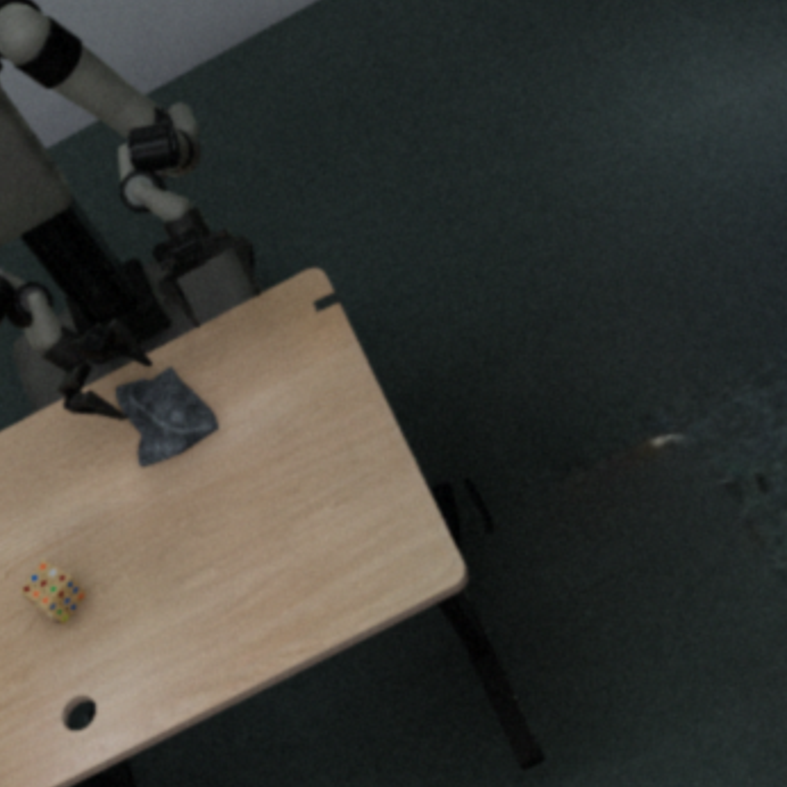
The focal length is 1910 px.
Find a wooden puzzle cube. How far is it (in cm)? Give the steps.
Position in the image: (46, 599)
Endpoints: (31, 575), (76, 609)
Apparent size = √((76 − 31)² + (609 − 575)²) = 56 px
Real size ≈ 7.8 cm
Distance = focal length × real size ÷ apparent size = 1910 × 7.8 ÷ 56 = 266.0 cm
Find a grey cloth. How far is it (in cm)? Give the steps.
Position in the image: (164, 428)
Endpoints: (134, 425), (203, 400)
Apparent size = √((203 − 134)² + (425 − 400)²) = 73 px
Real size ≈ 10.9 cm
Distance = focal length × real size ÷ apparent size = 1910 × 10.9 ÷ 73 = 285.2 cm
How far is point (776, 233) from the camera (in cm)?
337.0
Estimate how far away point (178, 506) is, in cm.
268.6
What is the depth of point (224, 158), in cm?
401.6
